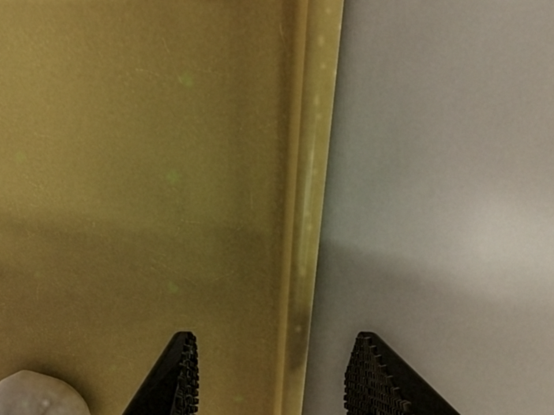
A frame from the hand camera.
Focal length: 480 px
Operator: Relative to the gripper, is pixel [420, 304] on the left? Format: JSON
Robot: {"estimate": false}
Operator: Relative to the gripper, is pixel [42, 131] on the left? Format: JSON
Robot: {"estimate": true}
Operator: How far forward, along the gripper's axis, is pixel [42, 131] from the tips of the jaws? Give it in centimetres. Format: JSON
Robot: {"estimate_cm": 3.9}
